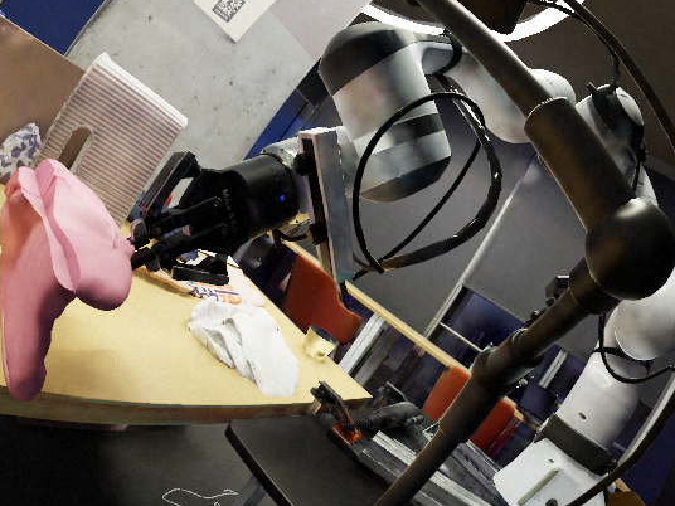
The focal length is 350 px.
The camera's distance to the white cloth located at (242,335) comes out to 0.530 m.
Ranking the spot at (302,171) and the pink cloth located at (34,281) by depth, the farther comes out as the spot at (302,171).
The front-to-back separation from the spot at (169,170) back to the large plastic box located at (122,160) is 0.134 m.
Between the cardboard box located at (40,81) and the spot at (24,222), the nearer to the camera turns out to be the spot at (24,222).
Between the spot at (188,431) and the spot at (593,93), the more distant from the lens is the spot at (188,431).
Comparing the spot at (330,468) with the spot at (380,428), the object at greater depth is the spot at (380,428).
